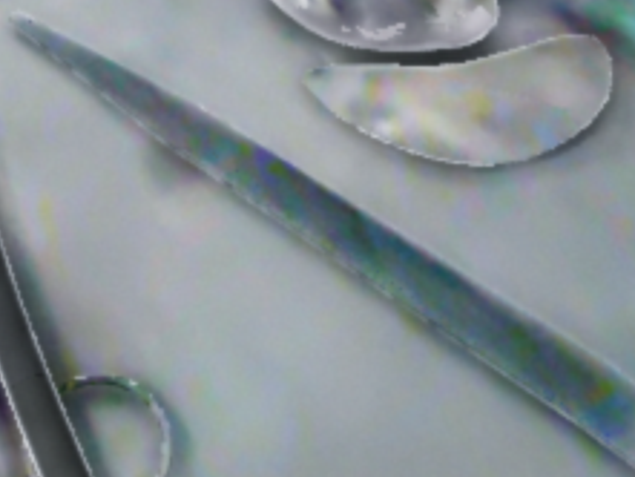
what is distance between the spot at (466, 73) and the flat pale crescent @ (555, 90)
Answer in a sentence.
The vector from the spot at (466, 73) to the flat pale crescent @ (555, 90) has a length of 3.9 cm.

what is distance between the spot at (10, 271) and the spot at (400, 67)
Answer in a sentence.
The vector from the spot at (10, 271) to the spot at (400, 67) has a length of 19.3 cm.

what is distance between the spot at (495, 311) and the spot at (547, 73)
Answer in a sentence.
The vector from the spot at (495, 311) to the spot at (547, 73) has a length of 11.4 cm.

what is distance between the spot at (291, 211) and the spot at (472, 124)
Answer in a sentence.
The vector from the spot at (291, 211) to the spot at (472, 124) has a length of 9.0 cm.

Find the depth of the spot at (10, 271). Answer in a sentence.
Measured from the camera, the spot at (10, 271) is 40.5 cm away.

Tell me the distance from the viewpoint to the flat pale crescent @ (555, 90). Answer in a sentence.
The distance between the camera and the flat pale crescent @ (555, 90) comes out to 46.4 cm.

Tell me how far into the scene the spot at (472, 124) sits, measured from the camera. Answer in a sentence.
The distance between the camera and the spot at (472, 124) comes out to 45.8 cm.

